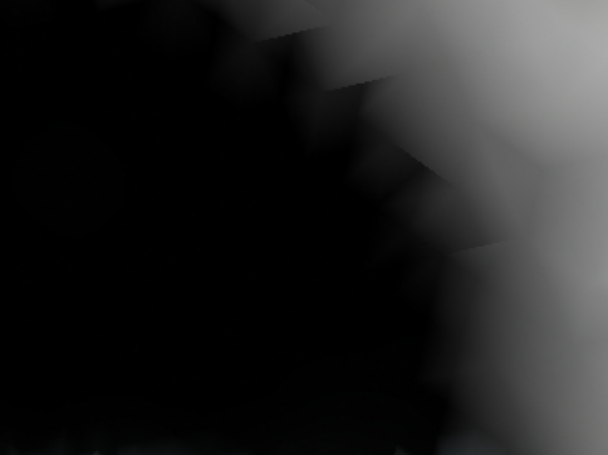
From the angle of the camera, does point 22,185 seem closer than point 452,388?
Yes

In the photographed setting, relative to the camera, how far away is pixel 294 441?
1480 millimetres

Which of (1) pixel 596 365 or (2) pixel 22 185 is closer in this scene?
(2) pixel 22 185

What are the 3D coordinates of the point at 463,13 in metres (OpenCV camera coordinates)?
(0.220, -0.300, 1.453)

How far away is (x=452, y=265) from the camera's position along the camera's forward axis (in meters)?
1.485

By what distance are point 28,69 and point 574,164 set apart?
0.801 metres

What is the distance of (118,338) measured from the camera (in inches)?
56.41

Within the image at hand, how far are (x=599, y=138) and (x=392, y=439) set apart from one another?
53.1cm

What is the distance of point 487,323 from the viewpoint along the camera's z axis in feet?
4.919

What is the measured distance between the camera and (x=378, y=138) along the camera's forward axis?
1.454 m

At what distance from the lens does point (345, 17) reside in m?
1.433

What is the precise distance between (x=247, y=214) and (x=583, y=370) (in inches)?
21.96

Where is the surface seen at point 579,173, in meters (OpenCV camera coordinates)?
(0.393, -0.075, 1.495)

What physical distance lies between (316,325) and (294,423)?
0.509ft

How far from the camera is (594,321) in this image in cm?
151.9

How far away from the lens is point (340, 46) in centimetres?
143.5

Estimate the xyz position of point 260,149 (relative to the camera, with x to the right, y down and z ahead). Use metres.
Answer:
(-0.065, -0.113, 1.434)

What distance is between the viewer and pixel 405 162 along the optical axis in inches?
57.57

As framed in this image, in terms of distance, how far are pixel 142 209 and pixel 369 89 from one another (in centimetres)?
36.9

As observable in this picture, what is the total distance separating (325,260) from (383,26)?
34.2 centimetres
